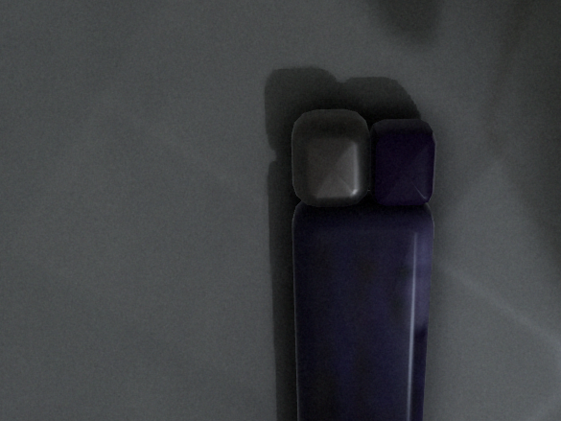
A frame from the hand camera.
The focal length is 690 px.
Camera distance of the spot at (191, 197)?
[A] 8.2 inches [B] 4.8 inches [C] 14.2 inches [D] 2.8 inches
[B] 4.8 inches
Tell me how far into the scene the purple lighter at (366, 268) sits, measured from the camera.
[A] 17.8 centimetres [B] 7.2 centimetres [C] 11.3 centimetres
[C] 11.3 centimetres
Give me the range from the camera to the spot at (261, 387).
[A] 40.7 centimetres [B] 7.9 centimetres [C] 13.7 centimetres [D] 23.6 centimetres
[C] 13.7 centimetres
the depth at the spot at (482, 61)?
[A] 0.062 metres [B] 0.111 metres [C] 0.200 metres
[B] 0.111 metres
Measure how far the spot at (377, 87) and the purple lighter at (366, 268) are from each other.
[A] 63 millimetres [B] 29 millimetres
[B] 29 millimetres
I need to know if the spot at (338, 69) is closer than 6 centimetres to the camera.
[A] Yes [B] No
[B] No
